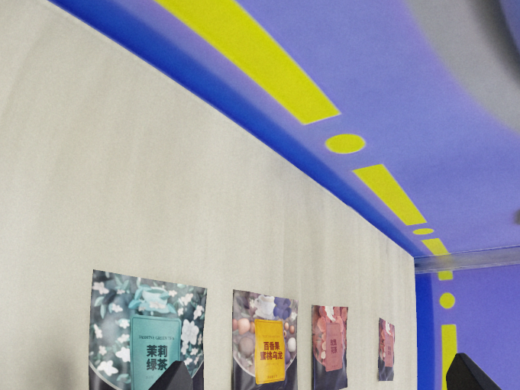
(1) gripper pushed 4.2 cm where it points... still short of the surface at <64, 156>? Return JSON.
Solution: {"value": true}
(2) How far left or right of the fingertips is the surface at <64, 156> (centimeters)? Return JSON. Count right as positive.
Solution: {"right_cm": -12.6}
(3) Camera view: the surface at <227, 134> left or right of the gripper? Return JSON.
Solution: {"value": "left"}
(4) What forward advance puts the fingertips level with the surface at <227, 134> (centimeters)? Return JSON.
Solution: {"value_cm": 19.7}
